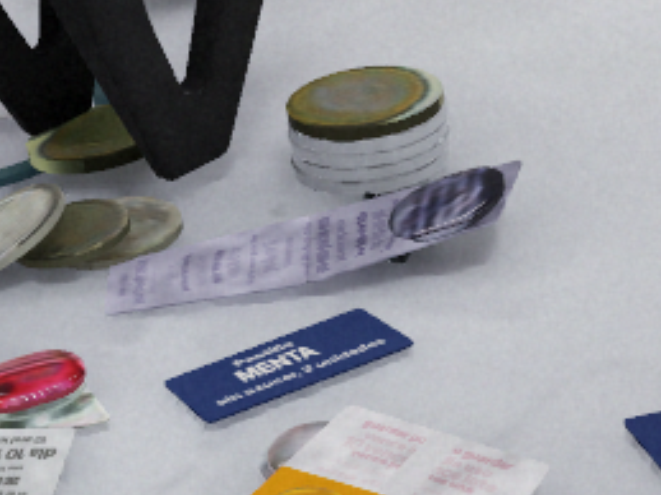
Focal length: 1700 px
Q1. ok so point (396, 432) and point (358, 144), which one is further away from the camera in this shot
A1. point (358, 144)

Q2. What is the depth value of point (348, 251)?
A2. 0.257 meters

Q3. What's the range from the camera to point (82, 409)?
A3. 0.234 meters

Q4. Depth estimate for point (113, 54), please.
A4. 0.264 meters

